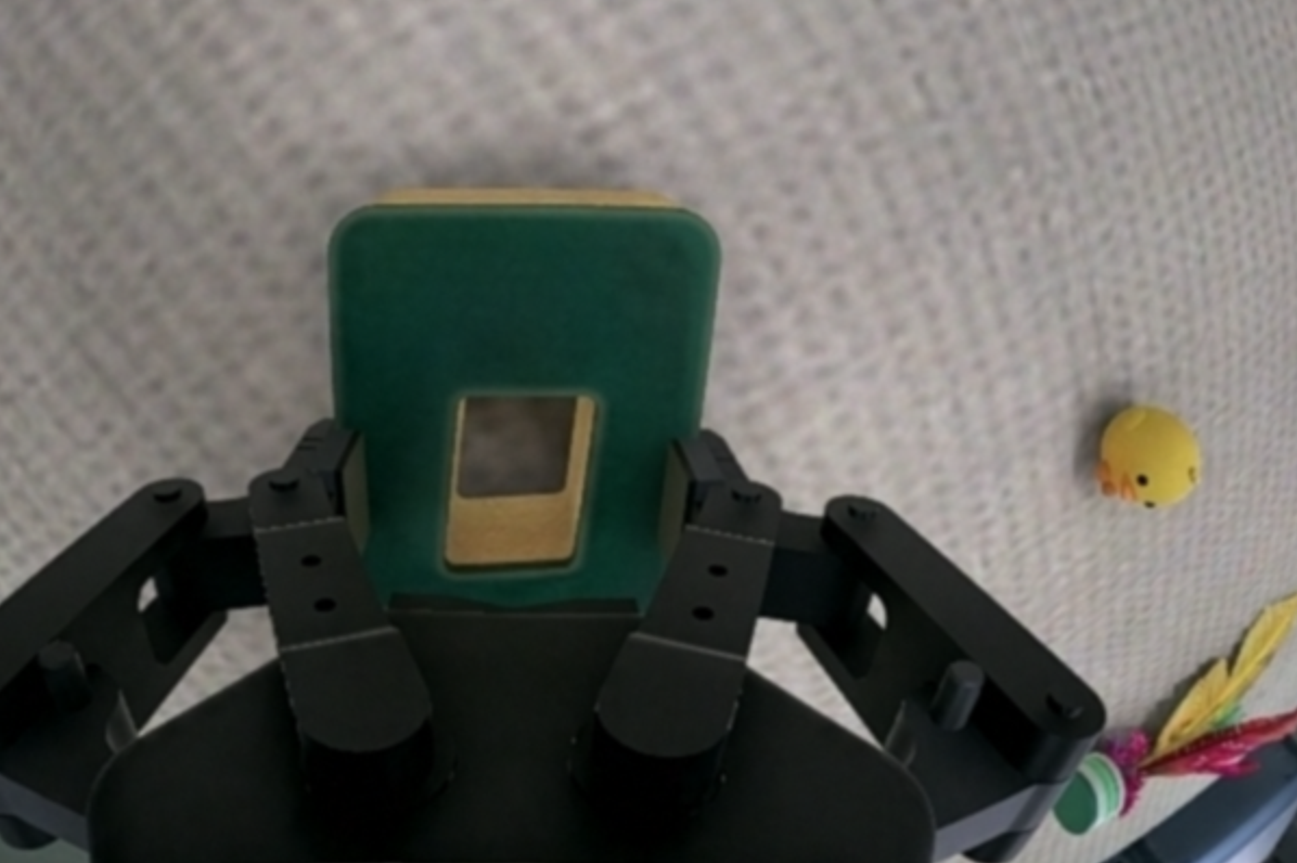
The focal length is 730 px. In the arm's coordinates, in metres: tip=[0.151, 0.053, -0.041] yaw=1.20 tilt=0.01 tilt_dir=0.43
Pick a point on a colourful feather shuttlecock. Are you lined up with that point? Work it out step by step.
Colourful feather shuttlecock: pixel (1178, 744)
Where the gripper would land: (516, 397)
Gap right in the picture ≈ 0.344 m
Gap up in the picture ≈ -0.185 m
Picture right, in the arm's axes = (cos(yaw), sin(yaw)) = (cos(1.20), sin(1.20)) = (0.362, 0.932)
Picture up, in the arm's axes = (-sin(yaw), cos(yaw)) = (-0.932, 0.362)
Move = gap right · picture right + gap up · picture up = 0.344 · (0.362, 0.932) + (-0.185) · (-0.932, 0.362) = (0.297, 0.254) m
Goal = tip + move = (0.151, 0.053) + (0.297, 0.254) = (0.448, 0.307) m
Distance to move = √(0.297² + 0.254²) = 0.391 m
Lined up (within 0.02 m)? 0.391 ≥ 0.02, so no
